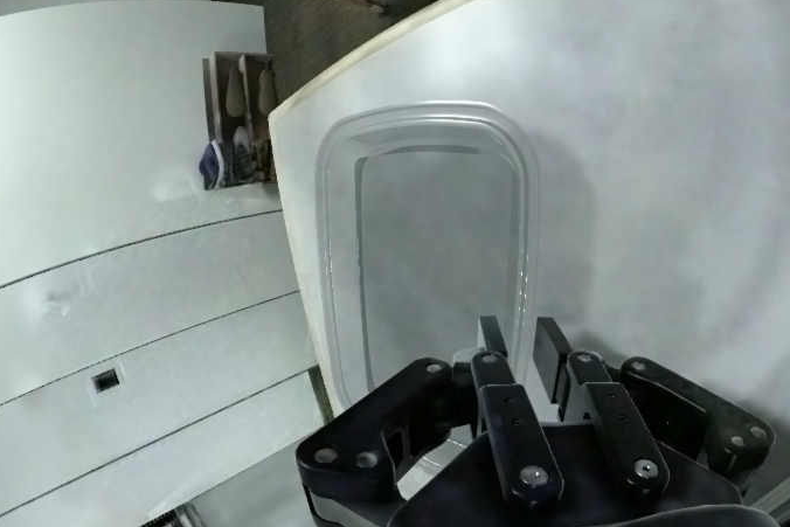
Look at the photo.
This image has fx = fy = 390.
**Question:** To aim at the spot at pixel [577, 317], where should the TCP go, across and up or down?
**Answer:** Slide 1.2 inches to the right and 0.3 inches up.

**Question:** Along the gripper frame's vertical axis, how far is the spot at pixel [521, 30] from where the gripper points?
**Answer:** About 5.5 inches up.

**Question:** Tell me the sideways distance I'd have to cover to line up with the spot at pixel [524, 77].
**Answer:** Something like 0.2 inches to the right.

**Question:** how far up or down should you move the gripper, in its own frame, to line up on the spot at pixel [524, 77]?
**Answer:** In the end effector's frame, the vertical correction needed to align with the spot at pixel [524, 77] is 4.6 inches up.

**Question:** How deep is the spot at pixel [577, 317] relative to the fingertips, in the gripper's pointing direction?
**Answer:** About 0.3 inches, forward only.

